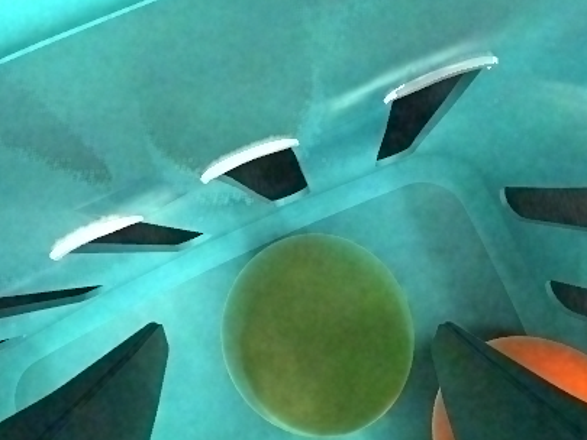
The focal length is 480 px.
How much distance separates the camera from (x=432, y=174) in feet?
0.501

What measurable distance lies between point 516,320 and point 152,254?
115 mm

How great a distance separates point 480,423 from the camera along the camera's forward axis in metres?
0.094

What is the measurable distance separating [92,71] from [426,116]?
0.437ft

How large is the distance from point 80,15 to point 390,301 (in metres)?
0.078

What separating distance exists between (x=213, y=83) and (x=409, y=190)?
118 mm

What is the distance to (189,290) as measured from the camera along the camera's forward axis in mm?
159

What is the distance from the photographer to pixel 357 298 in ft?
0.296

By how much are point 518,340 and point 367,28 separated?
118 millimetres

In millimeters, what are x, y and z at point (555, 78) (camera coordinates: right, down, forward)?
(46, -26, 83)

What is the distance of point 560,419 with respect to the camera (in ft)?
0.228

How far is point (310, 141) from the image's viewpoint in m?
0.082

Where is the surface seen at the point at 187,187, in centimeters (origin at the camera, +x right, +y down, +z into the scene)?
(-1.8, -0.6, 8.0)

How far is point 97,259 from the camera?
0.105m

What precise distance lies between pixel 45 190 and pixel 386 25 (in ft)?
0.138

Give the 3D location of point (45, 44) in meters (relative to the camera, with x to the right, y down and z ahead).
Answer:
(-0.016, -0.012, 0.030)

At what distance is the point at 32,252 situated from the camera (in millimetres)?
78

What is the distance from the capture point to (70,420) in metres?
0.068
